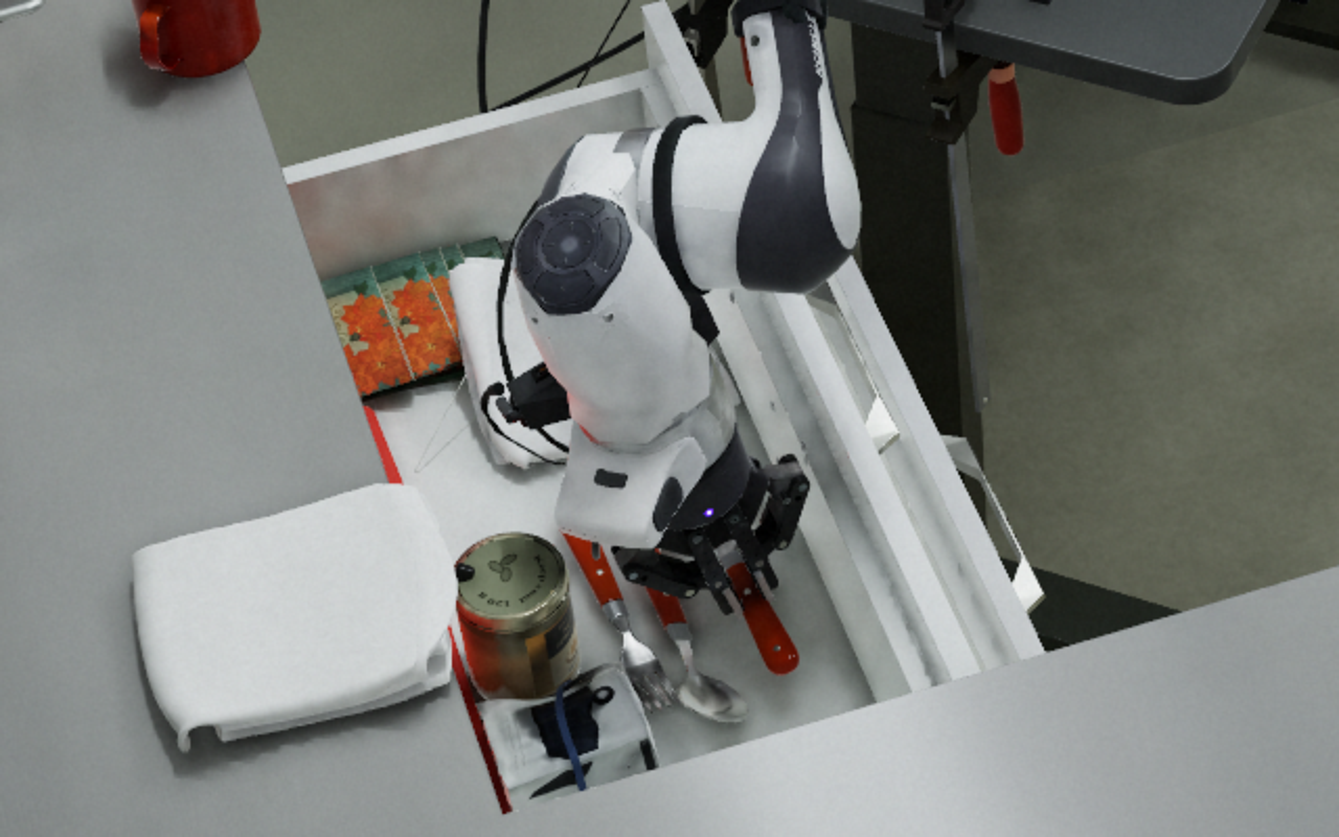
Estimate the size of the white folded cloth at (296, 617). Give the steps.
Real span ~ 18.4 cm
Opposite edges: (143, 659), (455, 575)
Span in pixels = sqrt((455 - 143)**2 + (659 - 575)**2) = 323 px
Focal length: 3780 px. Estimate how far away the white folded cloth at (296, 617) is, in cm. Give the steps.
Depth = focal length * real span / span in pixels = 3780 * 18.4 / 323 = 215.3 cm
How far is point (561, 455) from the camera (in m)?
2.497
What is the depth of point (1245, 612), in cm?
213.3
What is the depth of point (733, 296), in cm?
245.0
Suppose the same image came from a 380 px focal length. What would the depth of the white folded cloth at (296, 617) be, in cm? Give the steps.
Depth = focal length * real span / span in pixels = 380 * 18.4 / 323 = 21.6 cm
